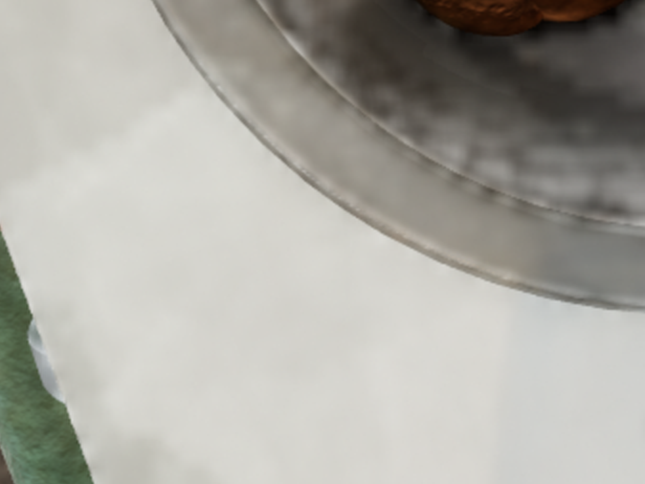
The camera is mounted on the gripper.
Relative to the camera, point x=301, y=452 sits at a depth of 22.4 centimeters.
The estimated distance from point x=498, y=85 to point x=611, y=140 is 2.0 centimeters.
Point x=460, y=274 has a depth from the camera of 22.3 centimeters.
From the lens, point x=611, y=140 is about 25.5 centimeters away.
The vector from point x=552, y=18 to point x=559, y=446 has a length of 7.1 centimeters.
